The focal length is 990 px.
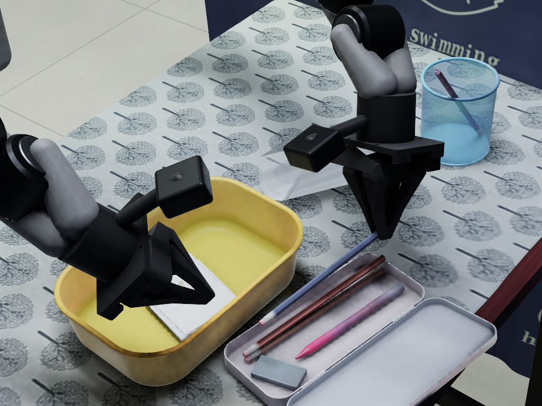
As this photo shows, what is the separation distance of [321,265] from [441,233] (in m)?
0.140

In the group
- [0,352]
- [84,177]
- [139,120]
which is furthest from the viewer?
[139,120]

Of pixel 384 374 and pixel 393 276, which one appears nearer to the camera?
pixel 384 374

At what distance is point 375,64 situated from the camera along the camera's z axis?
924 mm

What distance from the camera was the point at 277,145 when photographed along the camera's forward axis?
48.13 inches

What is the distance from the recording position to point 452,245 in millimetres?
1069

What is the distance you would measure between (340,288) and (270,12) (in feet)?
1.994

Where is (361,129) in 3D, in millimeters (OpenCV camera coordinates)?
(86, -70, 933)

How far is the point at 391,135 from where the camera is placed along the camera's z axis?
0.931m

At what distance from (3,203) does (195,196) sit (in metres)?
0.154

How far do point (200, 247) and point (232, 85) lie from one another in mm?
323

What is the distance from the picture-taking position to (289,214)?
40.40 inches

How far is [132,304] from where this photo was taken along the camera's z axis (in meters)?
0.851

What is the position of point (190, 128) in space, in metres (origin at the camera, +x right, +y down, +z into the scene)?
(-0.103, -0.095, 1.259)

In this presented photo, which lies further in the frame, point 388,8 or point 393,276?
point 393,276

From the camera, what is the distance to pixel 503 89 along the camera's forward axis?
1.289 meters

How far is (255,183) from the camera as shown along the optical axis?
116.7cm
